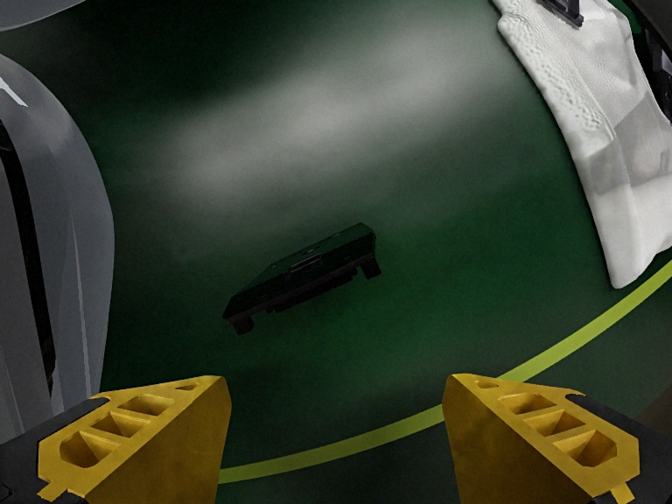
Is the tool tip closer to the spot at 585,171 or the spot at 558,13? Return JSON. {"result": "spot at 585,171"}
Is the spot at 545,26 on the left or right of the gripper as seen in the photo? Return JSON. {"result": "right"}
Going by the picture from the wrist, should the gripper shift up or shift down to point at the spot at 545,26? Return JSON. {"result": "up"}
